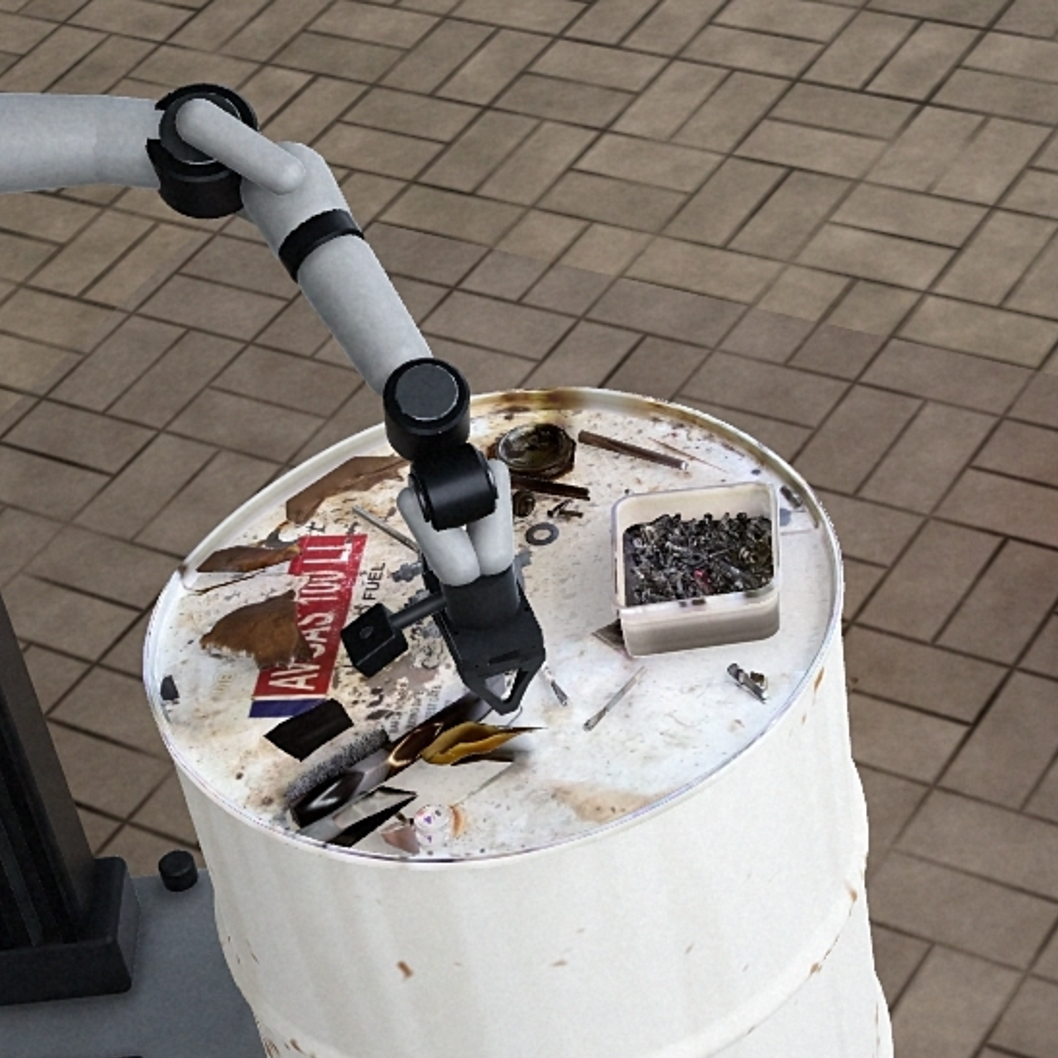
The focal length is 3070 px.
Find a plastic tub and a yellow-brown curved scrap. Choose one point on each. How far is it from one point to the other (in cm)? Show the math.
Plastic tub: at (697, 627), depth ≈ 248.2 cm
Yellow-brown curved scrap: at (469, 741), depth ≈ 243.4 cm
Difference in the image plane ≈ 20.6 cm
Depth difference = 248.2 − 243.4 = 4.8 cm
Distance = √(difference in the image plane² + depth difference²) = √(20.6² + 4.8²) = 21.2 cm
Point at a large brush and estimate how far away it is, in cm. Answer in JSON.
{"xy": [376, 751], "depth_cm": 245.5}
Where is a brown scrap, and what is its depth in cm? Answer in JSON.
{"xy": [345, 478], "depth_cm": 274.6}
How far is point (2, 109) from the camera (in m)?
2.348
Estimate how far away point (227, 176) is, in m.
2.330
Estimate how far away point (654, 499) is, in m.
2.574
